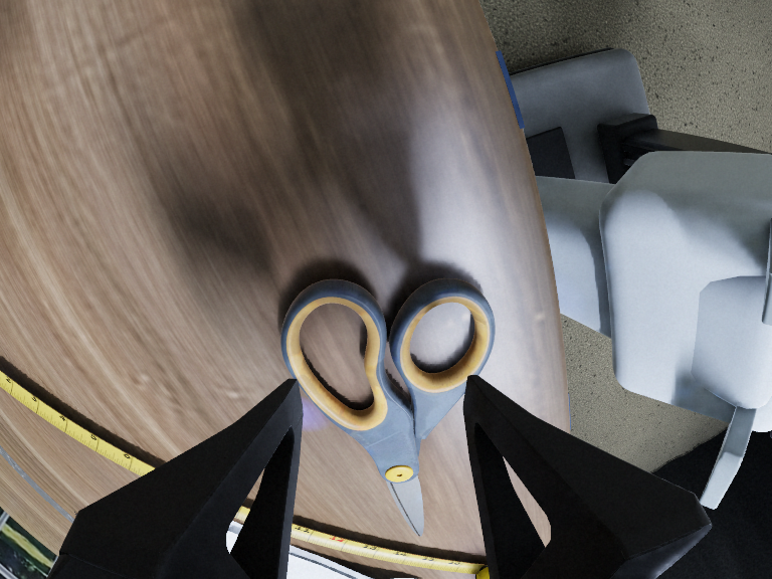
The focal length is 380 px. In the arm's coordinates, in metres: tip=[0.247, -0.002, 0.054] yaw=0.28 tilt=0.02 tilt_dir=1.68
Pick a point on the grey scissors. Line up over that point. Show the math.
Grey scissors: pixel (390, 411)
Spot straight below the gripper: (381, 343)
Offset right in the picture: about 0.004 m
Offset up in the picture: about -0.034 m
Picture right, in the arm's axes = (cos(yaw), sin(yaw)) = (cos(0.28), sin(0.28)) = (0.961, 0.276)
Picture up, in the arm's axes = (-sin(yaw), cos(yaw)) = (-0.276, 0.961)
Move = offset right * picture right + offset up * picture up = 0.004 * (0.961, 0.276) + (-0.034) * (-0.276, 0.961) = (0.013, -0.032) m
Goal = tip + move = (0.247, -0.002) + (0.013, -0.032) = (0.260, -0.034) m
Distance to move = sqrt(0.013^2 + (-0.032)^2) = 0.035 m
Lined up to begin with (within 0.02 m)? 0.035 >= 0.02, so no
